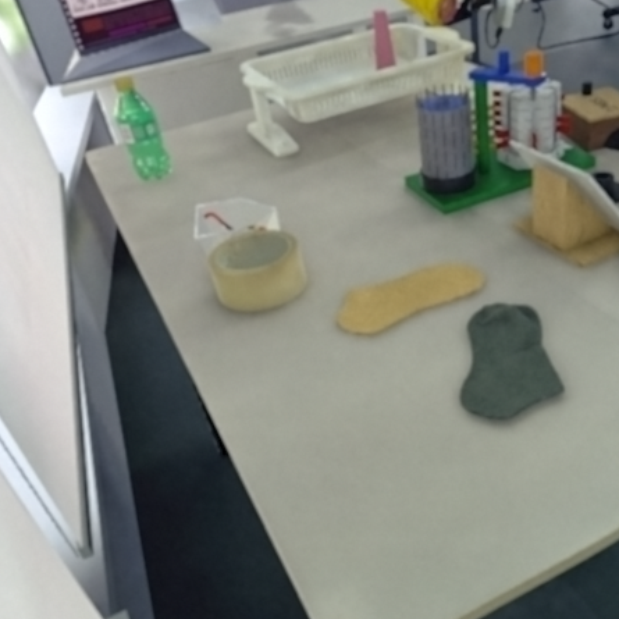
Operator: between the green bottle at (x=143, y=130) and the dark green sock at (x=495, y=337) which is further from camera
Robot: the green bottle
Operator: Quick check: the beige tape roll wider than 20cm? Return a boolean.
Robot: false
